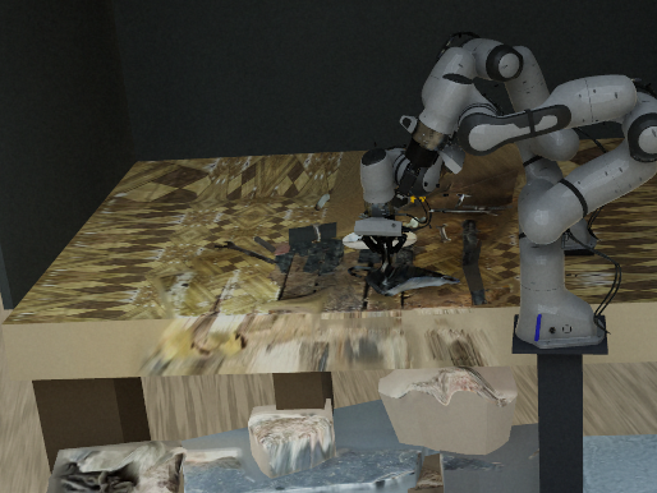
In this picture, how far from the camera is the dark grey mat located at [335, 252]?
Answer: 3.51 meters.
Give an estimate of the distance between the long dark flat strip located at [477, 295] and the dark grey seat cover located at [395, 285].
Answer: 0.24 meters.
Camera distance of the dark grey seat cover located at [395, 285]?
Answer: 3.22 meters.
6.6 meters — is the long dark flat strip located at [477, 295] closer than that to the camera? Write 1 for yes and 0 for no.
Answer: 1
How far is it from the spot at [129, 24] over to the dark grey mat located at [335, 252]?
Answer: 1.48 meters.
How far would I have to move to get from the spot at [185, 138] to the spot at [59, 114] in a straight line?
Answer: 0.86 meters.
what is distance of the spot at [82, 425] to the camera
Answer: 3.42 meters.
